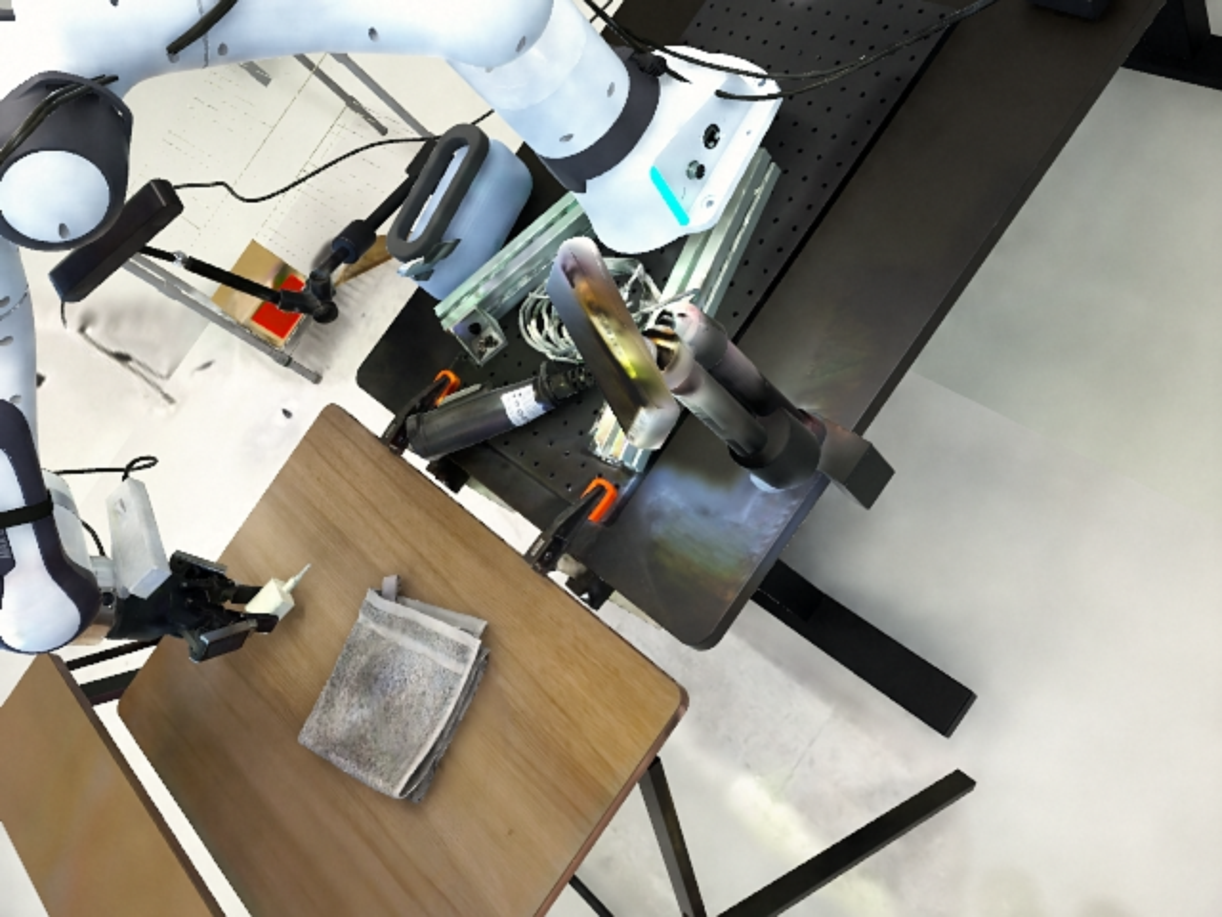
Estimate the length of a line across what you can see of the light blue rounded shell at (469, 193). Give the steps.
True span ~ 18.7 cm
Opposite edges: (419, 284), (499, 141)
Apparent span = sqrt((499 - 419)**2 + (284 - 141)**2) = 164 px
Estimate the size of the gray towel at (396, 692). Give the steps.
True span ~ 18.2 cm
Opposite edges: (354, 777), (439, 607)
Apparent span = sqrt((439 - 354)**2 + (777 - 607)**2) = 190 px
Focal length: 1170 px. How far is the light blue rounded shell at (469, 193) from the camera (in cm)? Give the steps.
Distance = focal length * true span / apparent span = 1170 * 18.7 / 164 = 133.4 cm
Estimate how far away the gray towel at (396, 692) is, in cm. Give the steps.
Distance = focal length * true span / apparent span = 1170 * 18.2 / 190 = 112.1 cm
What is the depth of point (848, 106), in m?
1.148
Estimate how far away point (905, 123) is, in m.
1.119
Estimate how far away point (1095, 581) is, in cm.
156.4
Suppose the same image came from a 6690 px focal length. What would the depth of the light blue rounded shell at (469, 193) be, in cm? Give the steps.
Distance = focal length * true span / apparent span = 6690 * 18.7 / 164 = 762.8 cm
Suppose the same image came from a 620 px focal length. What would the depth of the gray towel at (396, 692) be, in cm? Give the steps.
Distance = focal length * true span / apparent span = 620 * 18.2 / 190 = 59.4 cm
